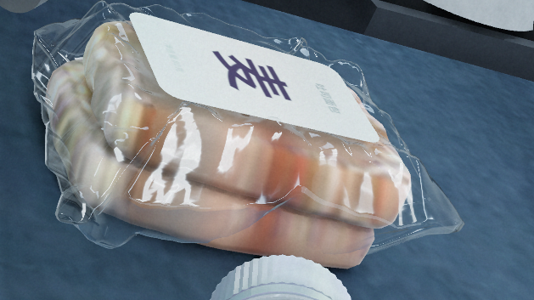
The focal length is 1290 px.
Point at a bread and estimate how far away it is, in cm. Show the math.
Location: (327, 166)
Opposite edges: (42, 118), (409, 150)
Size in pixels = sqrt((409 - 42)^2 + (150 - 118)^2) = 368 px
Real size ≈ 10.6 cm
Depth = focal length * real size / size in pixels = 1290 * 10.6 / 368 = 37.2 cm
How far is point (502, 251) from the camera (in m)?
0.459
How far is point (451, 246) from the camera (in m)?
0.445
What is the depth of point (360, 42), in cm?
57.6
